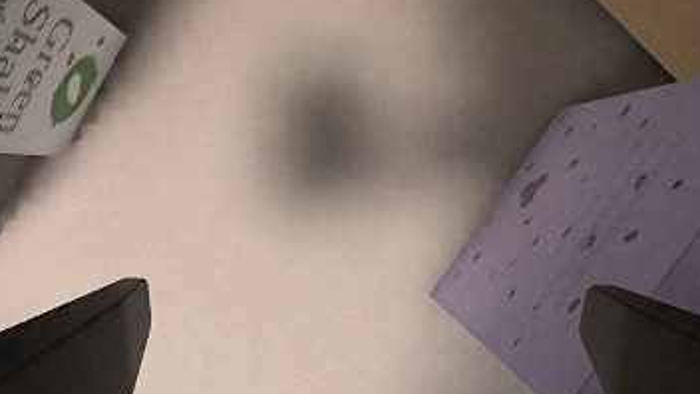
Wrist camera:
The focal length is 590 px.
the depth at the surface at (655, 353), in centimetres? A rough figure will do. 9 cm.
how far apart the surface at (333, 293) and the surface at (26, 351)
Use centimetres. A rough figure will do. 23 cm.
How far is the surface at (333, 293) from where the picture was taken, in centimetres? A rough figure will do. 29 cm.
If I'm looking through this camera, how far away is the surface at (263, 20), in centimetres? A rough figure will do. 28 cm.
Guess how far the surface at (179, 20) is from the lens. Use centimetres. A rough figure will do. 28 cm.
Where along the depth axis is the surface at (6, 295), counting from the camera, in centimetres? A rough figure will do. 28 cm.
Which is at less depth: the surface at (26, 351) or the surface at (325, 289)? The surface at (26, 351).
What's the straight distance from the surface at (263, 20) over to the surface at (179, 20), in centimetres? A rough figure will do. 4 cm.
